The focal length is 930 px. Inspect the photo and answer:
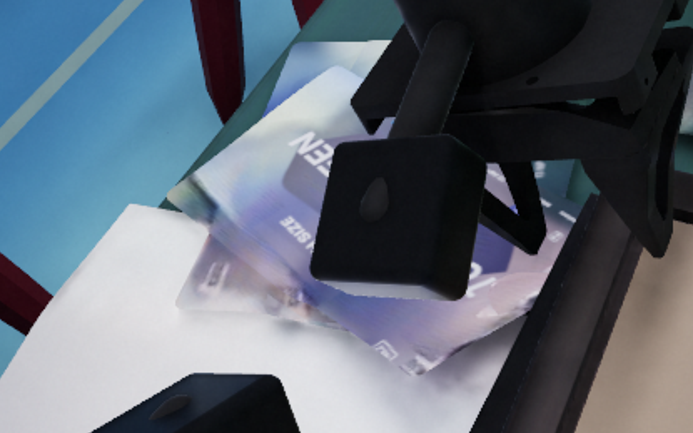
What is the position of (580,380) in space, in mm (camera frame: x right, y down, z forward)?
(84, 59, 334)

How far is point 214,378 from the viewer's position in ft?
0.82

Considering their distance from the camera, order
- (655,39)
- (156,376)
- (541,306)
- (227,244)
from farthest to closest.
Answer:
(227,244), (156,376), (541,306), (655,39)

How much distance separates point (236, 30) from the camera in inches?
62.71

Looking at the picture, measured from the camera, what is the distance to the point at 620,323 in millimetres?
343

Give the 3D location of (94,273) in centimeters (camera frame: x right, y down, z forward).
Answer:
(-15.9, 3.6, 58.4)

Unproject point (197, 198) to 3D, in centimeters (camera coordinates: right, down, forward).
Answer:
(-9.5, -1.2, 59.7)

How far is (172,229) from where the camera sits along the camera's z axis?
0.59 m

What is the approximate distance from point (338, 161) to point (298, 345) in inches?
10.35

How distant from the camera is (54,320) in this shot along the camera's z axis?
1.853 feet

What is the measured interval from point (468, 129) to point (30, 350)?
355mm

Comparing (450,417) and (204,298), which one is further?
(204,298)

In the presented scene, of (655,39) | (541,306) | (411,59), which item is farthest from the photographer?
(541,306)

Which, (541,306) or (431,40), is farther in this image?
(541,306)

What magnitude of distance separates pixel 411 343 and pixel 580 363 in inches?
5.74

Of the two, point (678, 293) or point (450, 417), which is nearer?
point (678, 293)

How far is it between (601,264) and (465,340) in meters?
0.11

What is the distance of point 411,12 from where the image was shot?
11.31 inches

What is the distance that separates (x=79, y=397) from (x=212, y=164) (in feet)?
0.58

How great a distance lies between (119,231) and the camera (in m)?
0.60

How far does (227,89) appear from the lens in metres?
1.67

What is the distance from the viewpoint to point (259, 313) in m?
0.53

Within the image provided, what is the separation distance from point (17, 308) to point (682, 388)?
1158 millimetres
